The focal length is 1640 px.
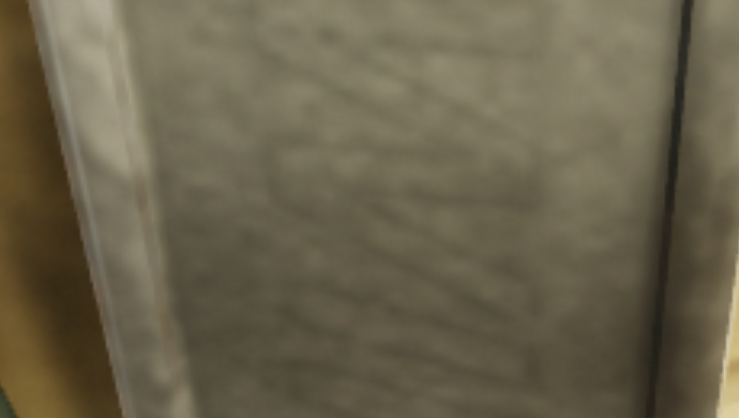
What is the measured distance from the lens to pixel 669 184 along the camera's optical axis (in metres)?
0.114

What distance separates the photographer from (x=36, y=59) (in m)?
0.150

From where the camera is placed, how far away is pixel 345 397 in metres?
0.134

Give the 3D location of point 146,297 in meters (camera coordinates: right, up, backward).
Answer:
(-0.017, -0.007, -0.128)

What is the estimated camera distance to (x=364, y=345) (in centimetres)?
13.0

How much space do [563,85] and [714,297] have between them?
2.2 cm

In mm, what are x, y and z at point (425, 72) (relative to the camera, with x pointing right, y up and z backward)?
(4, 9, -110)

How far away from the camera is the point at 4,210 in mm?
163

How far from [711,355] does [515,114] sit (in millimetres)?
27

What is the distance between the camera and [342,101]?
0.370 feet

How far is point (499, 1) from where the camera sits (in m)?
0.105

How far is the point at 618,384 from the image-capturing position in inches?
5.07

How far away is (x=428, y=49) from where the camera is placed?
4.29 inches

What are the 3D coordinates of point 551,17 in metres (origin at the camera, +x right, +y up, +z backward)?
(0.012, 0.012, -0.106)

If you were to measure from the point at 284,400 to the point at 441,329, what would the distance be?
0.053 feet

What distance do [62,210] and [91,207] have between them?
0.138ft
